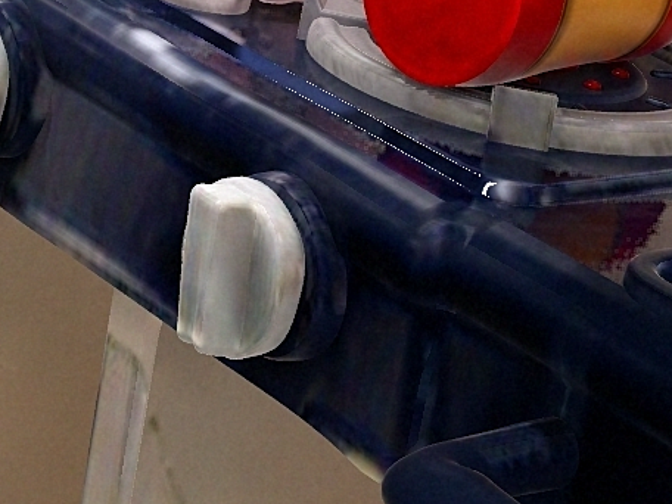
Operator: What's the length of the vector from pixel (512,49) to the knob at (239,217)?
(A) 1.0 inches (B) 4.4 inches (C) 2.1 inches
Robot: C
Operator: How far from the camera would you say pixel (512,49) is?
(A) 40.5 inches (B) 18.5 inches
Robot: B
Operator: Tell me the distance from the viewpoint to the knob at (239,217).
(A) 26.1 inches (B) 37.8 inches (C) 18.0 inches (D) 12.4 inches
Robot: C
